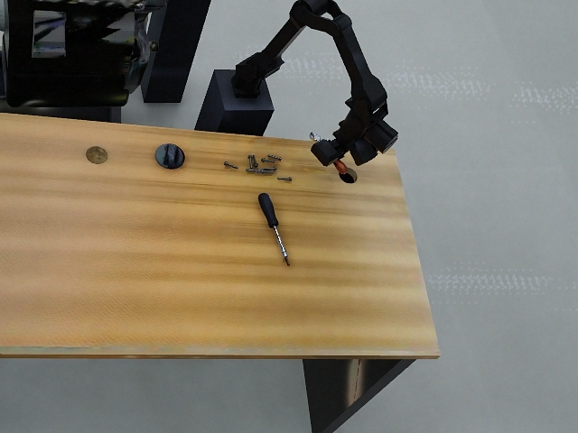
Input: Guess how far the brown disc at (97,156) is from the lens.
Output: The brown disc at (97,156) lies at roughly 1.90 m from the camera.
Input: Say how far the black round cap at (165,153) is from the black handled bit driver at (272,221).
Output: From the black round cap at (165,153) to the black handled bit driver at (272,221) it is 0.31 m.
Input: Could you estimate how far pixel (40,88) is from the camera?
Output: Relative to the camera, pixel (40,88) sits at a depth of 2.29 m.
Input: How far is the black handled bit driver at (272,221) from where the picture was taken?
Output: The range from the camera to the black handled bit driver at (272,221) is 1.93 m.
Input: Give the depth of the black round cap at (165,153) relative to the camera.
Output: The black round cap at (165,153) sits 1.95 m from the camera.
